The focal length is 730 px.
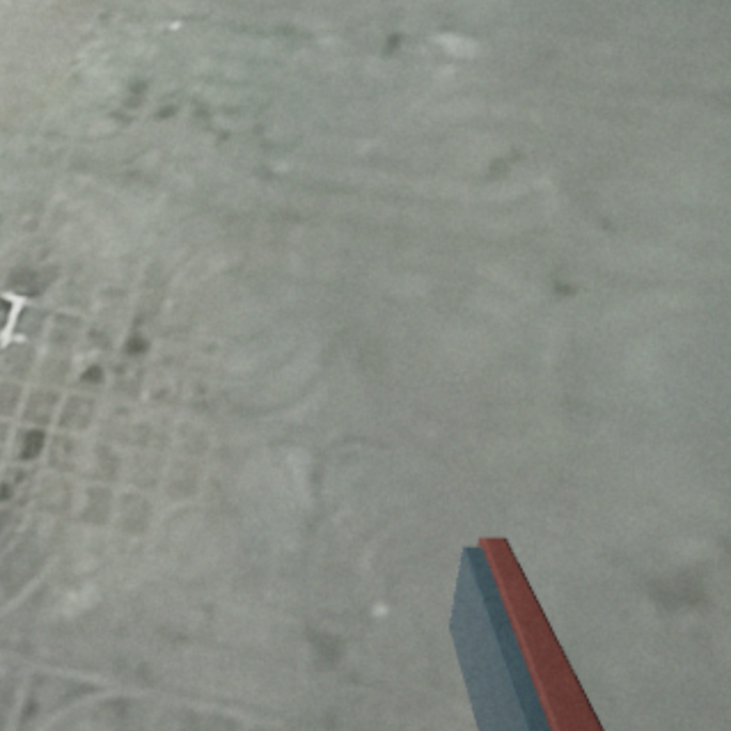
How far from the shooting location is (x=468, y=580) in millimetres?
127

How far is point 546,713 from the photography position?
0.108 m

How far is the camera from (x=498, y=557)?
0.418ft

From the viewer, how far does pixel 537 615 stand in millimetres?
120

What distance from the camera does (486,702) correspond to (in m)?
0.122

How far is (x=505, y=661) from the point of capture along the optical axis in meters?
0.114

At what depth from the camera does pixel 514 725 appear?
0.111 metres

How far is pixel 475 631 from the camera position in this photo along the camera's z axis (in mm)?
125

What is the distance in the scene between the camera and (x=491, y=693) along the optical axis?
12.0 centimetres
